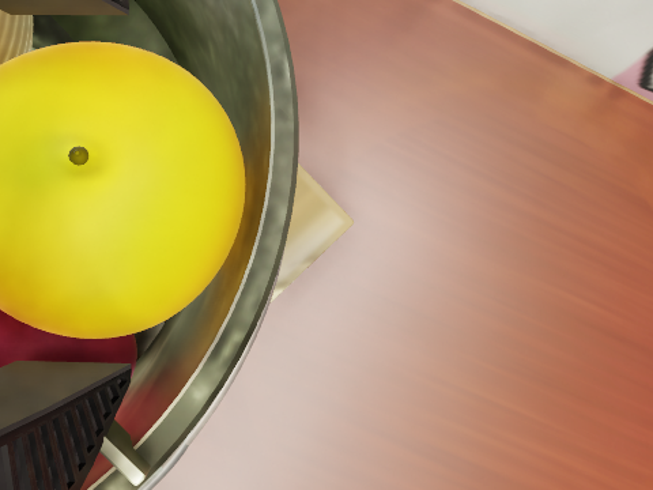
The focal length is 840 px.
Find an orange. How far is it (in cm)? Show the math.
Location: (158, 204)
Endpoints: (111, 43), (111, 337)
Apparent size = 337 - 43 = 294 px
Actual size ≈ 7.0 cm
Depth = focal length × actual size / apparent size = 840 × 7.0 / 294 = 20.0 cm
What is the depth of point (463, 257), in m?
0.384
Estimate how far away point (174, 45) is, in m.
0.280
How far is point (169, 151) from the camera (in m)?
0.192
